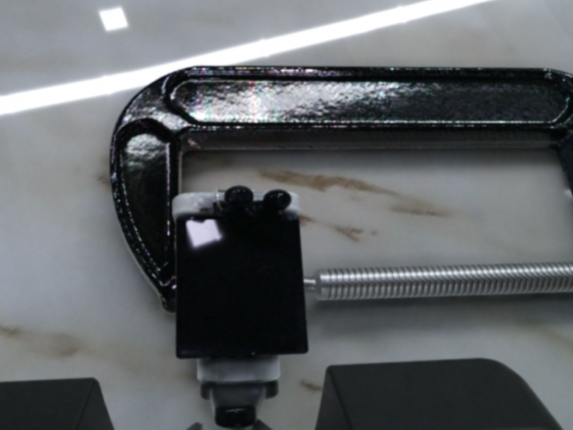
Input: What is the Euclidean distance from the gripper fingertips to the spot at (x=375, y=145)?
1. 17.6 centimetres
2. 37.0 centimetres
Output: 1. 17.6 centimetres
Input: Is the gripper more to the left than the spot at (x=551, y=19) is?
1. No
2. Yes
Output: 2. Yes
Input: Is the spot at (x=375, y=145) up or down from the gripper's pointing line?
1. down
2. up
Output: 2. up
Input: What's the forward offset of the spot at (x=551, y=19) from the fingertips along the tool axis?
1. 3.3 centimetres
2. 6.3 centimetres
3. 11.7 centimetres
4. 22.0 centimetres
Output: 4. 22.0 centimetres
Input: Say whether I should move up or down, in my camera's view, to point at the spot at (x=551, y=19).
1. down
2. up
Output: 2. up
